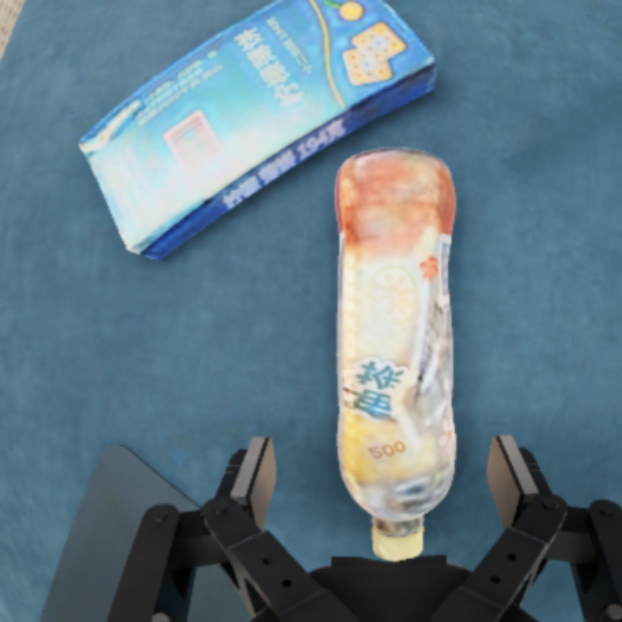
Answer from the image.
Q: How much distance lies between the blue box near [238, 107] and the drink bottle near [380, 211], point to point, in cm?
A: Looks like 11.3 centimetres.
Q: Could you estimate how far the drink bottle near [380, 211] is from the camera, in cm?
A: 20.5 centimetres or so.
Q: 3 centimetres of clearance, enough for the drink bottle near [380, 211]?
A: no
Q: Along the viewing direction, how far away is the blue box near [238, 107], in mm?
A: I'd say 232 millimetres.
